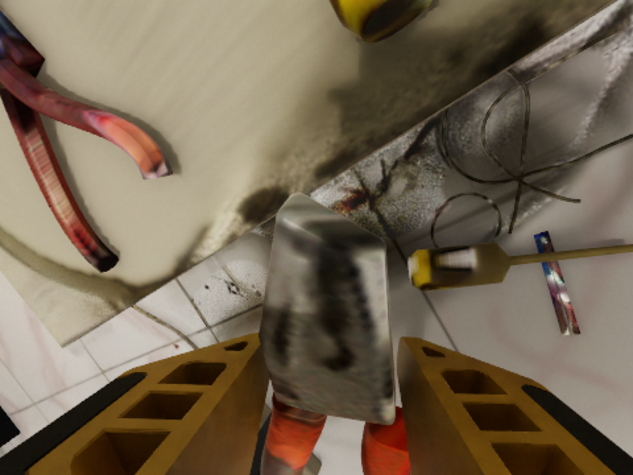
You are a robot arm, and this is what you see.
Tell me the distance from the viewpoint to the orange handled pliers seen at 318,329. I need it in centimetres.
7.3 cm.
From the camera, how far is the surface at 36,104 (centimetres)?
13.5 cm.
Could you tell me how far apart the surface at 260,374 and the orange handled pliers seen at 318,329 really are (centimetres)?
2.7 cm.
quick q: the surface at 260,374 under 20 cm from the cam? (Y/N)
Y.
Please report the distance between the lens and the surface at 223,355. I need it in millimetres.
79 mm.
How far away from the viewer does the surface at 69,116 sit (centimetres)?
13.0 cm.
